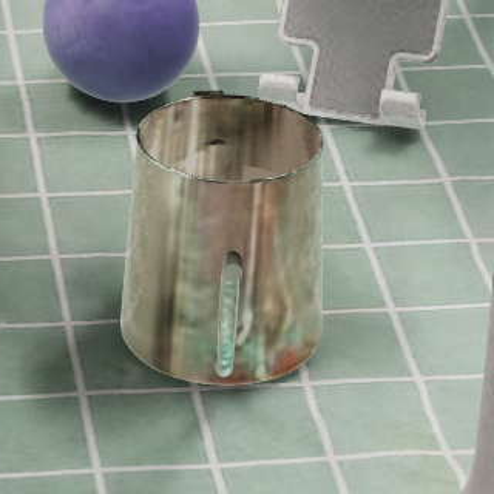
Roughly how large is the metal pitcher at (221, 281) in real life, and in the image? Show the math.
True size ≈ 10.5 cm
Edge pixels: (221, 385), (223, 91)
Size in pixels = √((223 - 221)² + (385 - 91)²) = 294 px
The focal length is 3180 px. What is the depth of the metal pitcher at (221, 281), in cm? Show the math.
Distance = focal length · true size / size in pixels = 3180 · 10.5 / 294 = 113.6 cm
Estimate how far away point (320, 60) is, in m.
1.273
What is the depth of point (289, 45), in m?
1.281
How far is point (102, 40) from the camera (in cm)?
124.4
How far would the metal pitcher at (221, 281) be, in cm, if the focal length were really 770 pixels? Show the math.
Distance = focal length · true size / size in pixels = 770 · 10.5 / 294 = 27.5 cm
